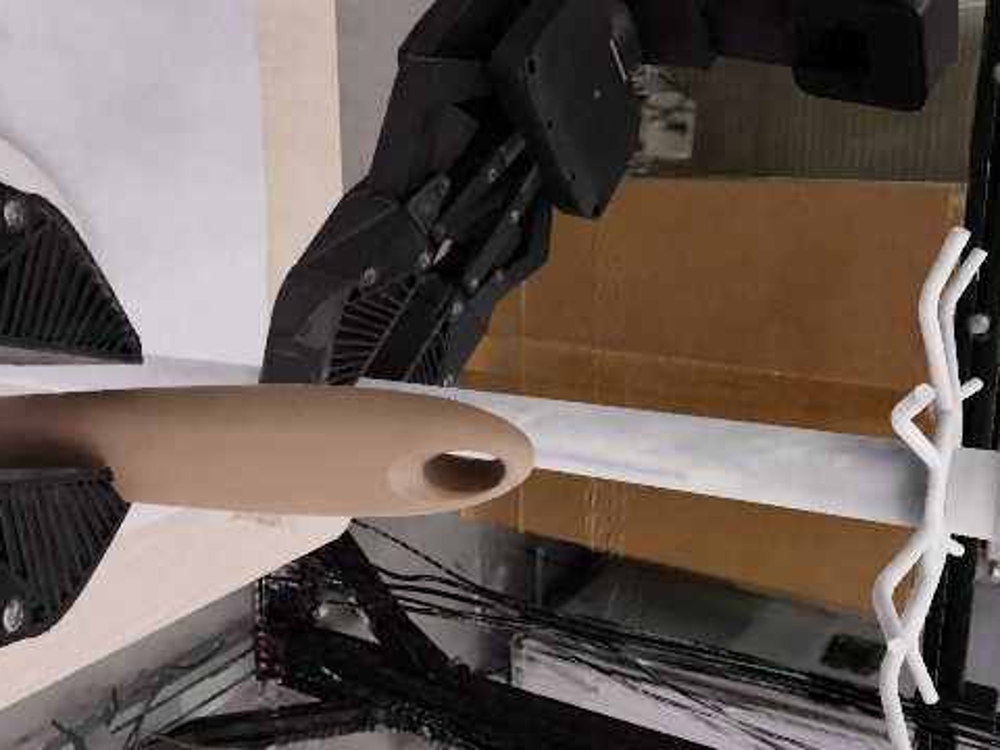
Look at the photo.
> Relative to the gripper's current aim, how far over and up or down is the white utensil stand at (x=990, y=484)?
Right: 18 cm; down: 1 cm
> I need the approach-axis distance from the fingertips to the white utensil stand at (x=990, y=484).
Roughly 4 cm
